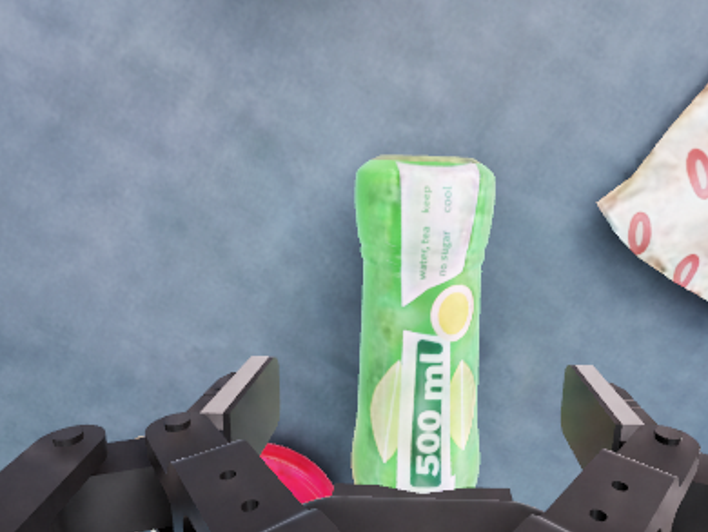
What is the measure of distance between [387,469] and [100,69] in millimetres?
241

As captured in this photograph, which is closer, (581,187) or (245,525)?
(245,525)

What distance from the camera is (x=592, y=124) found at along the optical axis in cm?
23.2

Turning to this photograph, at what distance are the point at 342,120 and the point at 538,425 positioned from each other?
20.1 centimetres

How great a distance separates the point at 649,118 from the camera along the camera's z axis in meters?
0.227

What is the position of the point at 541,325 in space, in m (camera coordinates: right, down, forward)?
(0.105, 0.033, 0.255)

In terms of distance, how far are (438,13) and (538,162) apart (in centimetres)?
8.7

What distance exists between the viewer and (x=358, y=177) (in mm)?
209

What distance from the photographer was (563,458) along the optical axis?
10.54 inches

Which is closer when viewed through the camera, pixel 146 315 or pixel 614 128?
pixel 614 128

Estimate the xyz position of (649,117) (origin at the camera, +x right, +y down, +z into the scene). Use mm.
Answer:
(149, -75, 227)

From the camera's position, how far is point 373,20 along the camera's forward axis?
24.0 cm

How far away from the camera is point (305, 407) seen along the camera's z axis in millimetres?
285

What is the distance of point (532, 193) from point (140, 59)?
0.685ft

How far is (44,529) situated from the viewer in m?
0.083

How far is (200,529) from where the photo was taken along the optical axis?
71 mm

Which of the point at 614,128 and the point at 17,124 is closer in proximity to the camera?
the point at 614,128

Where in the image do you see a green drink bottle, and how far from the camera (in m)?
(409, 364), 0.207 m
